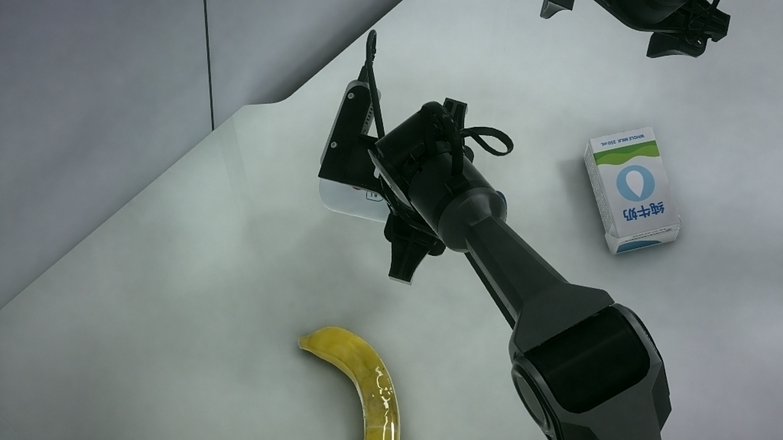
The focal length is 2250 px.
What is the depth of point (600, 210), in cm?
214.6
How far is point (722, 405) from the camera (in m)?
2.080
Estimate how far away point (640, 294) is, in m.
2.122
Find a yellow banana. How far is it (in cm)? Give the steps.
Pixel: (343, 342)
Opposite edges: (322, 328), (399, 437)
Size in the image = √((399 − 322)² + (437 − 328)²) = 133 px
Actual size ≈ 12.6 cm
Depth = focal length × actual size ÷ size in the image = 2250 × 12.6 ÷ 133 = 213.2 cm
